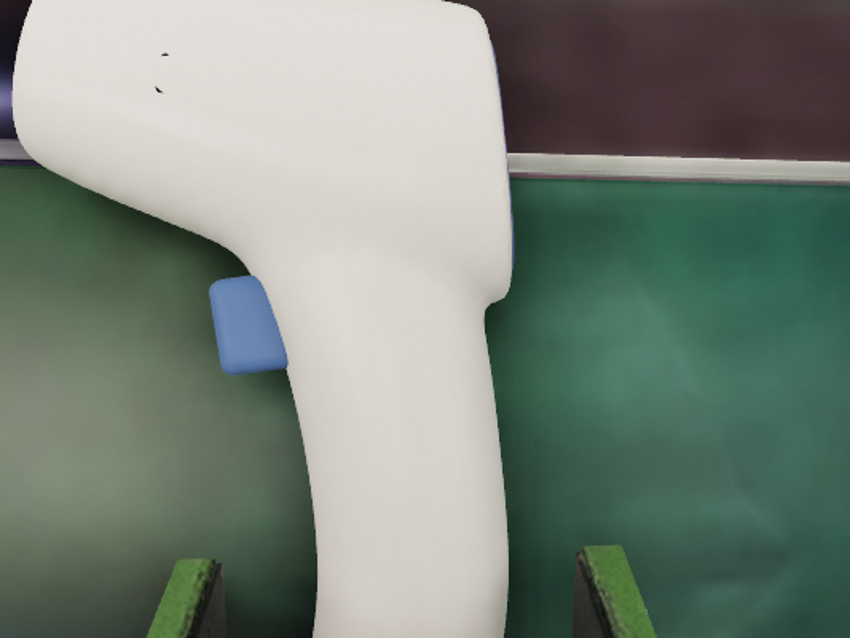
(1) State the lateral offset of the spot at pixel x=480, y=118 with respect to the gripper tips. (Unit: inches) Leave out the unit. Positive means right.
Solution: +0.6
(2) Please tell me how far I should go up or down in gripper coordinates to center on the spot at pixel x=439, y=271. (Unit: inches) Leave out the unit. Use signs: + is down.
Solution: -2.4
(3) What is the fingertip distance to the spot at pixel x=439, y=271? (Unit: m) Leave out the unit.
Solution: 0.062
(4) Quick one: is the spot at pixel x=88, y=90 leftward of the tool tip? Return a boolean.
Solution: true
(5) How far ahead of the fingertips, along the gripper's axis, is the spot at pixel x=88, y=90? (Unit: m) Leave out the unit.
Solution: 0.011
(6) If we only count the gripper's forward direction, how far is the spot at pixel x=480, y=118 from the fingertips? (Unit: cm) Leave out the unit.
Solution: 0.9
